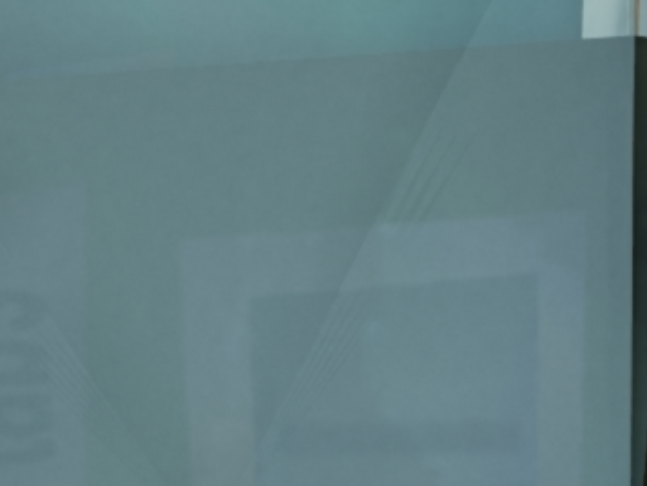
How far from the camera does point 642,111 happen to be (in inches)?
3.59

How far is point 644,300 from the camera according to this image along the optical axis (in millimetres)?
92

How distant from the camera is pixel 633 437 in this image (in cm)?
9.2

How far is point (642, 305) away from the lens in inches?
3.61

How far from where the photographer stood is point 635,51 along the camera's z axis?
9.1 centimetres

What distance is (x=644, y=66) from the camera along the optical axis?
3.58 inches

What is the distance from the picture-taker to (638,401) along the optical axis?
9.2 cm
